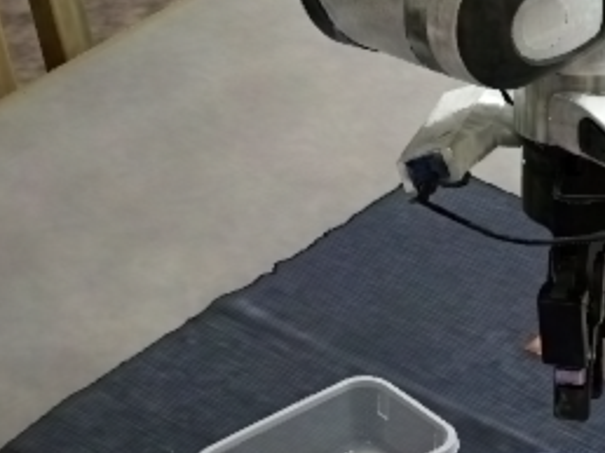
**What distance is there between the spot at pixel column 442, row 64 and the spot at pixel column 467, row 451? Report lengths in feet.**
1.3 feet.

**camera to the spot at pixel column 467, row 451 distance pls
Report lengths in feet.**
10.9 feet.

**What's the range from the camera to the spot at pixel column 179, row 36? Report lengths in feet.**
12.4 feet.

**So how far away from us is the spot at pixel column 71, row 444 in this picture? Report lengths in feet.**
11.0 feet.

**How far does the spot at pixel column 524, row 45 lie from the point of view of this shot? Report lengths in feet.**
9.8 feet.

